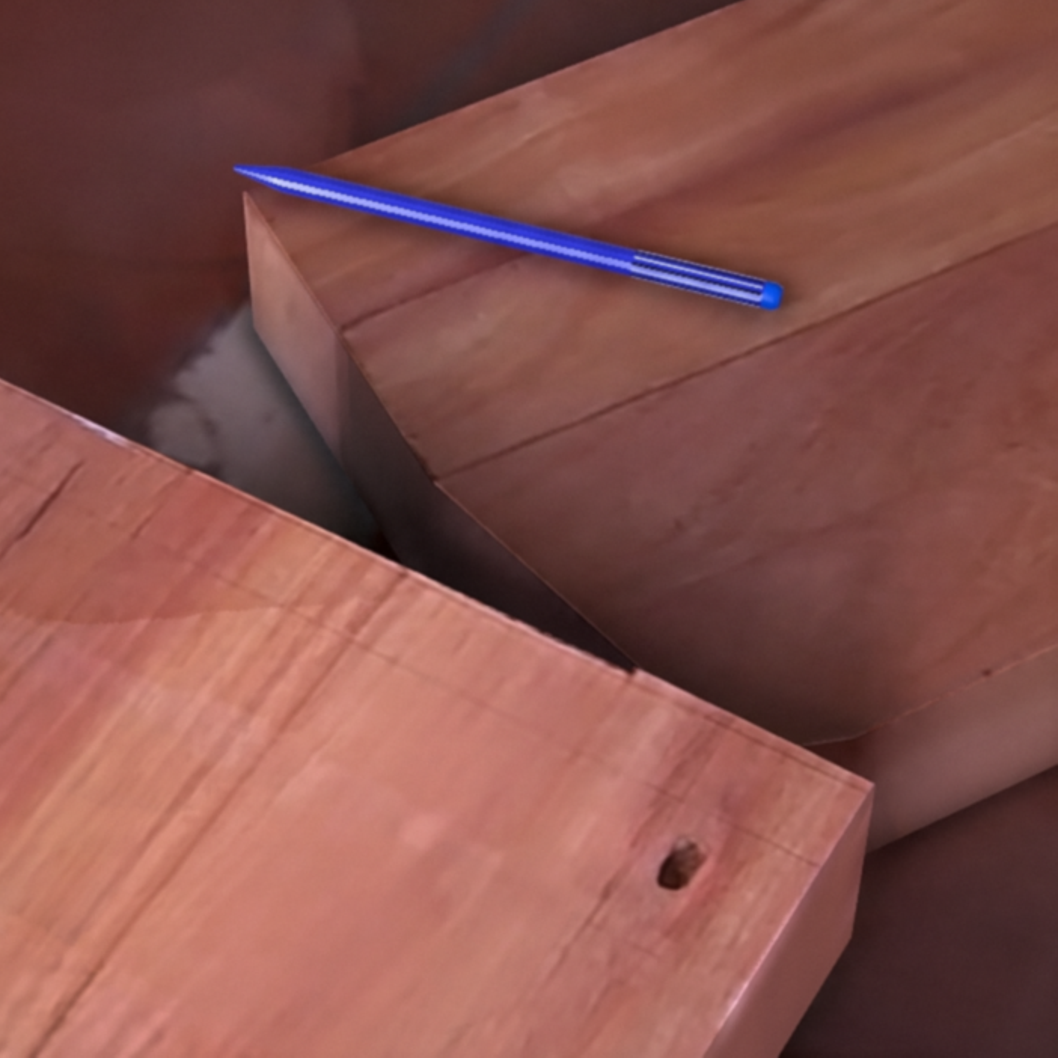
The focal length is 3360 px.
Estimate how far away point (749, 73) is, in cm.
87.2
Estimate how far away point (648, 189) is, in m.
0.847
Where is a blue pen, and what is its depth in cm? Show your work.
Pixel: (562, 249)
Endpoints: (233, 167), (781, 298)
Apparent size = sqrt((781 - 233)^2 + (298 - 167)^2) = 563 px
Real size: about 14.3 cm
Depth = focal length * real size / apparent size = 3360 * 14.3 / 563 = 85.3 cm
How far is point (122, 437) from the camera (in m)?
0.726
